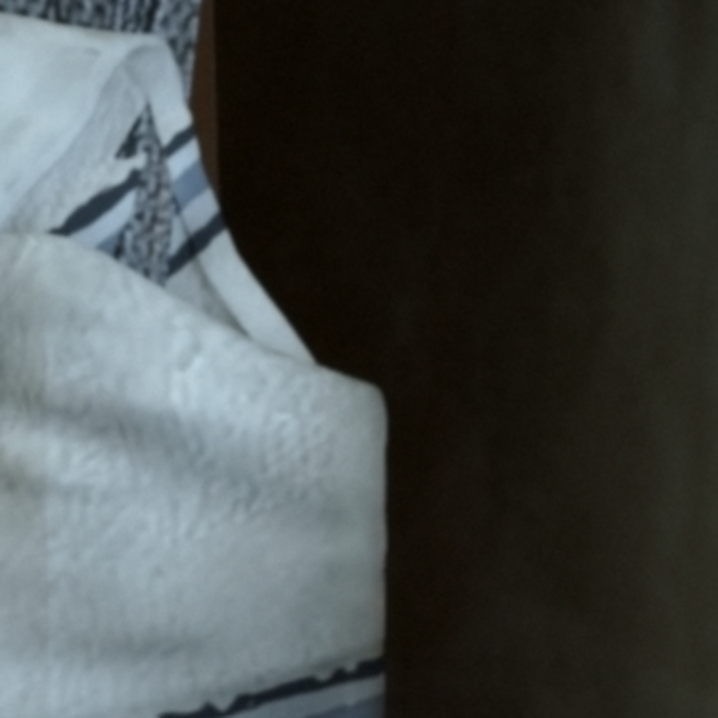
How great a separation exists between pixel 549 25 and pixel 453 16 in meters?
0.05

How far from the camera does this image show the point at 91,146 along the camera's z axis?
0.743 feet

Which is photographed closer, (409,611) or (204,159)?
(204,159)

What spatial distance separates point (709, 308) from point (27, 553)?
0.369 ft

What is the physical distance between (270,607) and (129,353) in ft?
0.14

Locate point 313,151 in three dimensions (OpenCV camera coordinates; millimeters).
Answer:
(-13, -58, 481)

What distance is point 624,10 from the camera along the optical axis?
293mm

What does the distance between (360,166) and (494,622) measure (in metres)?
0.14

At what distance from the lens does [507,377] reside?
0.34m

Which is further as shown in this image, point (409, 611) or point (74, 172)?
point (409, 611)

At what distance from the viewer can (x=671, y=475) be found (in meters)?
0.28

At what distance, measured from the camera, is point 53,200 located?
226 mm

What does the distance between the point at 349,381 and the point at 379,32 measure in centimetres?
20.1

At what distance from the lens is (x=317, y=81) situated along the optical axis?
47.7 cm

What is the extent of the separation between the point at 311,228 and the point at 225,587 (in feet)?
0.85

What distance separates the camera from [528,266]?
333 mm

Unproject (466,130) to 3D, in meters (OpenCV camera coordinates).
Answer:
(0.023, -0.049, 0.366)

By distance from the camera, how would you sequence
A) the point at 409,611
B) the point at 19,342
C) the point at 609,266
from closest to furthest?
1. the point at 19,342
2. the point at 609,266
3. the point at 409,611

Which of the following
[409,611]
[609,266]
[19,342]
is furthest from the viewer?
[409,611]

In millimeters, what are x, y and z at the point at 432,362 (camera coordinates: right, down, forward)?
(17, 1, 388)

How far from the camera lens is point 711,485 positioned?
0.26 metres

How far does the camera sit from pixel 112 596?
22.9 centimetres
